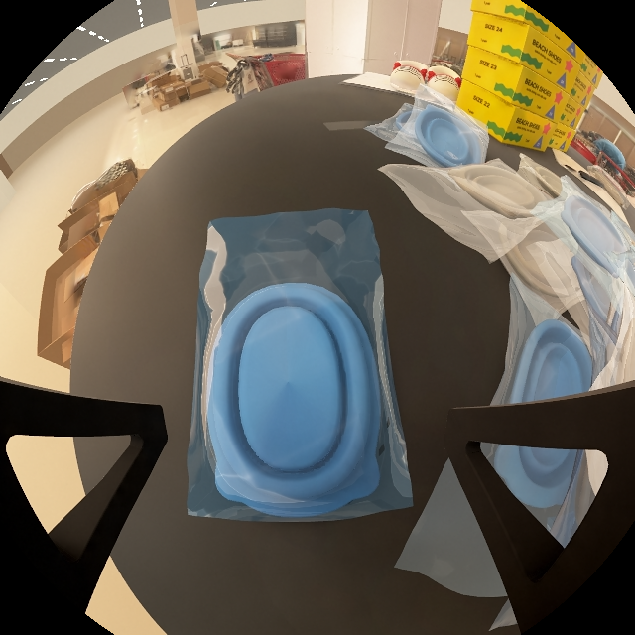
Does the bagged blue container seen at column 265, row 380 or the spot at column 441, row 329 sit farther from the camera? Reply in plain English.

Between the spot at column 441, row 329 and the bagged blue container seen at column 265, row 380, the one that lies farther from the camera is the spot at column 441, row 329.

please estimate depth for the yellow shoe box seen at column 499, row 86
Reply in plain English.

Measured from the camera, the yellow shoe box seen at column 499, row 86 is 9.6 inches away.

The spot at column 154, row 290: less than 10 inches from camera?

yes

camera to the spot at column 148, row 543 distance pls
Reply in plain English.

The camera depth at the spot at column 148, row 543 is 3.6 inches.

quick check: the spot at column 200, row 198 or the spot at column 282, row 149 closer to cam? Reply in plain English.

In the depth comparison of the spot at column 200, row 198 and the spot at column 282, row 149, the closer one is the spot at column 200, row 198.

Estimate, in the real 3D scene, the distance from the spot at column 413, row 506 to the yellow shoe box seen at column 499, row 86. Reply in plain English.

distance from the spot at column 413, row 506 to the yellow shoe box seen at column 499, row 86 is roughly 23.3 inches

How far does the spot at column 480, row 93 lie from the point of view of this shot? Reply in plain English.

From where the picture was taken, the spot at column 480, row 93 is about 11.5 inches away.

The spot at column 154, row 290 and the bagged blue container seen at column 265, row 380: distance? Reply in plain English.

distance from the spot at column 154, row 290 to the bagged blue container seen at column 265, row 380 is roughly 4.8 inches

